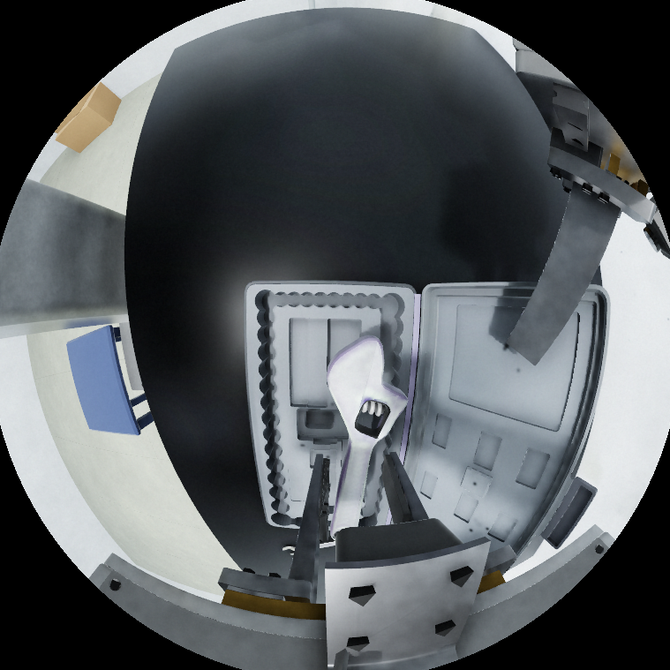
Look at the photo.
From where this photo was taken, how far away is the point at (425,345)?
around 166 millimeters
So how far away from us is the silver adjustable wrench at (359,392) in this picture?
around 108 millimeters
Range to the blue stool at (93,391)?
around 468 millimeters
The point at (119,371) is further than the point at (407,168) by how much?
around 301 millimeters
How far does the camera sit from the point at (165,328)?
around 186 millimeters
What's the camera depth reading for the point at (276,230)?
around 178 millimeters
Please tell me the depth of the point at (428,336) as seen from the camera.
around 165 millimeters
